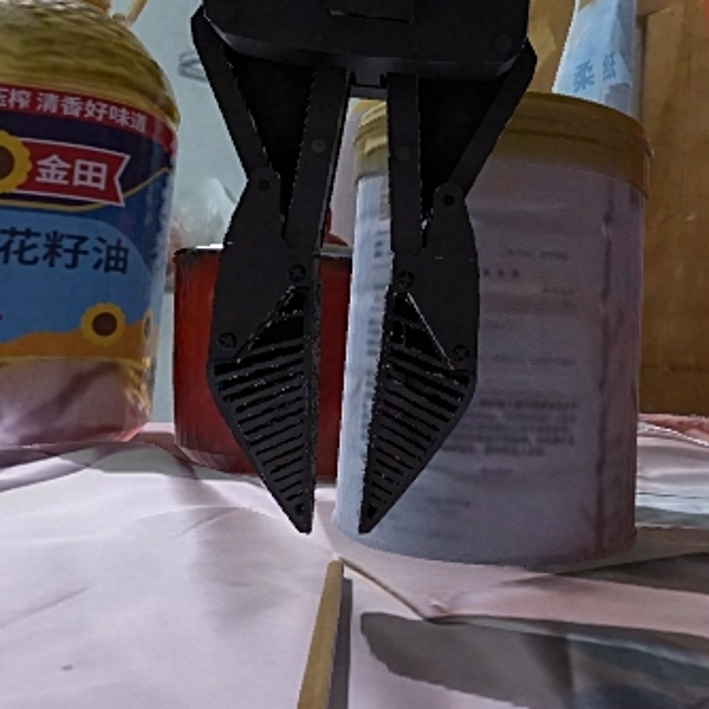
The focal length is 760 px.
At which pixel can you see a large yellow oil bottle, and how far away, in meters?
(45, 113), 0.469 meters

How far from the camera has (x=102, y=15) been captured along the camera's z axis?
50.6cm

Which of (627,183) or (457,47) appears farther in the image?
(627,183)

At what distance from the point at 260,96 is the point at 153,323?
362mm

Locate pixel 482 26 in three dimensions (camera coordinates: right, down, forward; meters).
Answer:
(0.031, -0.081, 0.177)

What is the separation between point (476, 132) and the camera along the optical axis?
0.20 meters

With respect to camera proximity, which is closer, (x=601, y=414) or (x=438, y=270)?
(x=438, y=270)

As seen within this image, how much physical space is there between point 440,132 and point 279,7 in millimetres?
53

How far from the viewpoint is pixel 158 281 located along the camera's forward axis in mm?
546

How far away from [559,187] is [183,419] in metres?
0.27

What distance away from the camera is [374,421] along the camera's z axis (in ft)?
0.68

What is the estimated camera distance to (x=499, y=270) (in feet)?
0.86

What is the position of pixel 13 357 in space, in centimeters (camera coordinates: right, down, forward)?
(-18.8, -0.1, 47.1)

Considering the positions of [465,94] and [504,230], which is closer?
[465,94]

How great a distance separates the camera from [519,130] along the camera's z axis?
26.1 centimetres

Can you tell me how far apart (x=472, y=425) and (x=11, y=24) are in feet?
1.28

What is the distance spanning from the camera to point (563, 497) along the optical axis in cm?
26.6

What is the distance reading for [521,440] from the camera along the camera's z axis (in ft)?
0.86
